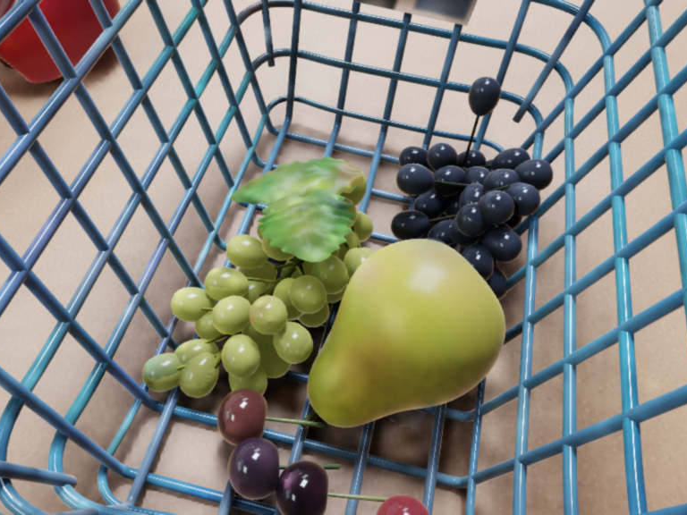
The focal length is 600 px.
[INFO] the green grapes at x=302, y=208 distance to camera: 26 centimetres
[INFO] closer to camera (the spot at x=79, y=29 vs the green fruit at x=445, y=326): the green fruit at x=445, y=326
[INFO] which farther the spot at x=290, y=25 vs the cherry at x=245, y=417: the spot at x=290, y=25
